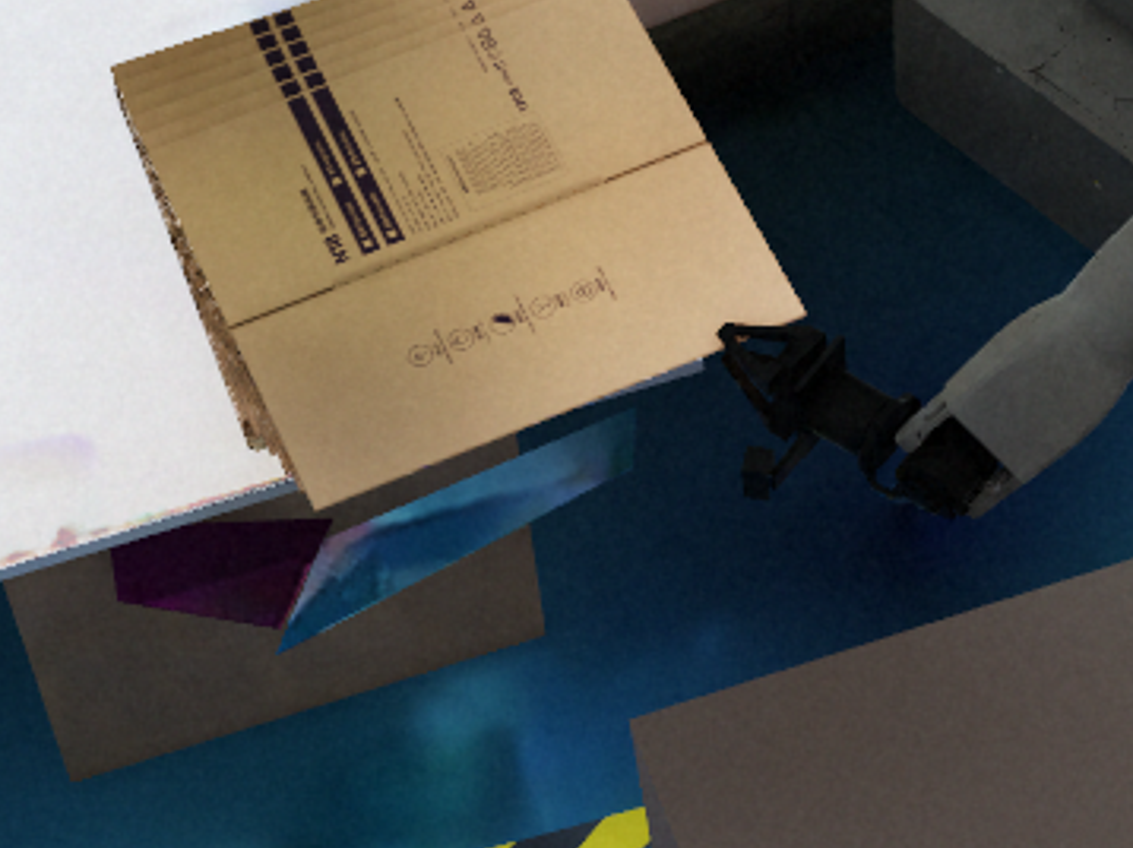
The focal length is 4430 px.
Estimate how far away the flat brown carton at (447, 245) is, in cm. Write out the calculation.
True size ~ 43.8 cm
Edge pixels: (231, 332), (706, 142)
Size in pixels = sqrt((706 - 231)**2 + (332 - 142)**2) = 512 px
Depth = focal length * true size / size in pixels = 4430 * 43.8 / 512 = 379.0 cm
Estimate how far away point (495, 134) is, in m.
3.808
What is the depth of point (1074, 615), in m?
3.064
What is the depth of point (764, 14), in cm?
434.2
